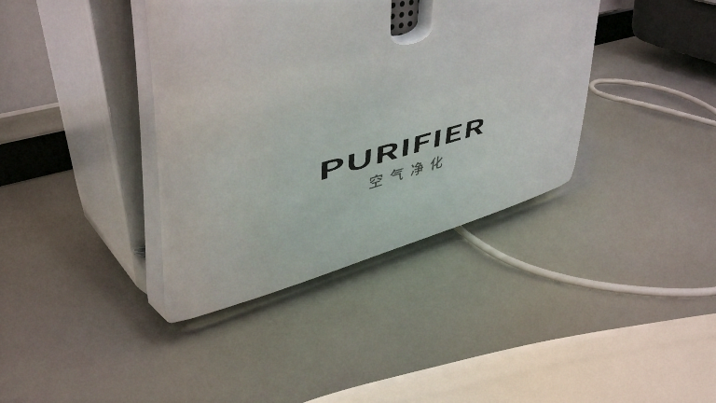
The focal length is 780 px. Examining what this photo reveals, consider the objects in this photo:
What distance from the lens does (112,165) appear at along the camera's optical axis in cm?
49.8

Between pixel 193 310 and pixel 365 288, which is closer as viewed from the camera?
pixel 193 310

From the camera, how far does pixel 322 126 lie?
0.494 meters

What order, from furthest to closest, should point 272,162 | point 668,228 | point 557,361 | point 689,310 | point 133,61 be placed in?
point 668,228
point 689,310
point 272,162
point 133,61
point 557,361

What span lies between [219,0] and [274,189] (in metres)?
0.128

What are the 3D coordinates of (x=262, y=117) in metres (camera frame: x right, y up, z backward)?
(-0.057, 0.050, -0.468)

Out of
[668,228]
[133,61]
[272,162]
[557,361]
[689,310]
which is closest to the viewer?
[557,361]

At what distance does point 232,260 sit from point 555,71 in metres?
0.284

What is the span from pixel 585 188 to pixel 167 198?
404 mm

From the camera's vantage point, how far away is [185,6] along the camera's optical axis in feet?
1.362

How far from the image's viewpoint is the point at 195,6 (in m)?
0.418

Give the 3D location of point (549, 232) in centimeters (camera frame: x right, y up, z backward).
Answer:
(15.7, -2.6, -64.0)

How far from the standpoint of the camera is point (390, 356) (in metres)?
0.501

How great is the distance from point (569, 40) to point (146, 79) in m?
0.326

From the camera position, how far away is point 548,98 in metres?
0.608

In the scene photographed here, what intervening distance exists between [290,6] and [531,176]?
0.927 feet

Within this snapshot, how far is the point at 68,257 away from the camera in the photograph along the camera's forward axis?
62.2cm

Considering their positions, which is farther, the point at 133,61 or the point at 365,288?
the point at 365,288

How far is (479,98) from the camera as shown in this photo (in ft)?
1.837

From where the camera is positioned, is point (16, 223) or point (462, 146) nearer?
point (462, 146)

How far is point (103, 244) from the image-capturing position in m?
0.638

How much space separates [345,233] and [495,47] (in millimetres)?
167

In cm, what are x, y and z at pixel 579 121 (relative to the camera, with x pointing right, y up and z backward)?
(18.4, 6.6, -64.9)
